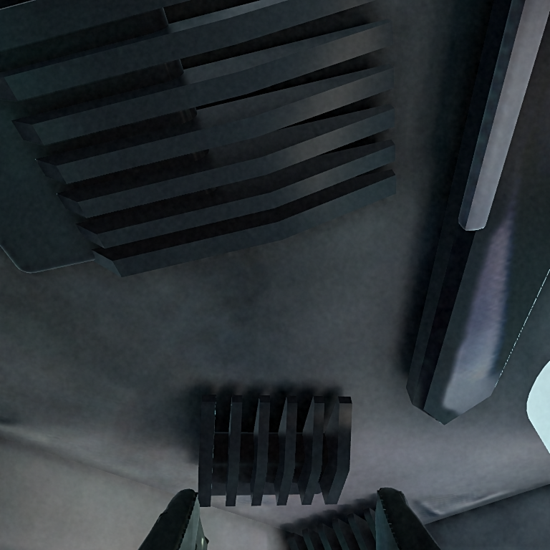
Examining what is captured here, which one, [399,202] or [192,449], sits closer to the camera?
[399,202]

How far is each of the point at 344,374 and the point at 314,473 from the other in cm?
2.5

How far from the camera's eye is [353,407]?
11.0 centimetres

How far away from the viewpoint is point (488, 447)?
130mm

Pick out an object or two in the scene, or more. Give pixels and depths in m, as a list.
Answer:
- black clipper guard (273, 456): 0.105 m

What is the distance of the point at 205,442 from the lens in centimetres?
9.5

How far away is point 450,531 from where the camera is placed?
0.535 ft

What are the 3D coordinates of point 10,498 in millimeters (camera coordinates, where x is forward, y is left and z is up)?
(103, 66, -56)

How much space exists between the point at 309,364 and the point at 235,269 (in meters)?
0.033

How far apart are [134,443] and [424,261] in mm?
91

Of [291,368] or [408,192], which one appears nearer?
[408,192]

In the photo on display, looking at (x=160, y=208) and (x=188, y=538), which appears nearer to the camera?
(x=160, y=208)

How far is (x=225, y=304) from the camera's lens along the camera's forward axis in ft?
0.271

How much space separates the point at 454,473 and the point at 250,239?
0.126 meters

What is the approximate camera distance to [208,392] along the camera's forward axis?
0.101 m

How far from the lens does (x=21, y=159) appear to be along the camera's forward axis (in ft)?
0.177

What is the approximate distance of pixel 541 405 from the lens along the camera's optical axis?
9.9cm

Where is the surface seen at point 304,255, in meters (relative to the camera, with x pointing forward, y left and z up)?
(0.076, -0.006, 0.004)
